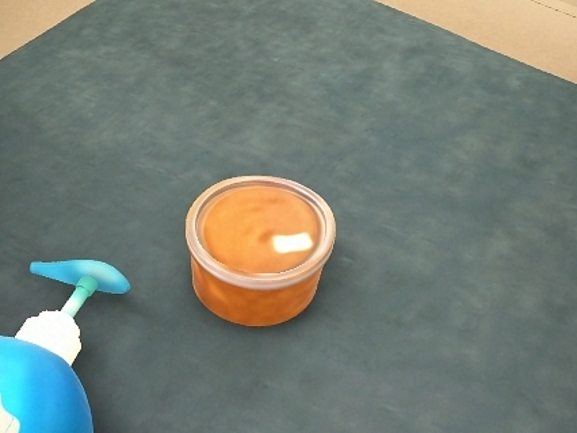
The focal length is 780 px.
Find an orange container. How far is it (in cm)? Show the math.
Position in the image: (274, 301)
Edge pixels: (193, 288), (311, 299)
Span in pixels = √((311 - 193)² + (299 - 288)²) = 119 px
Physical span ≈ 7.8 cm
Depth = focal length × physical span / span in pixels = 780 × 7.8 / 119 = 51.1 cm
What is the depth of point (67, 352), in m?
0.432
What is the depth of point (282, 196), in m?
0.514
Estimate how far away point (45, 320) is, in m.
0.433
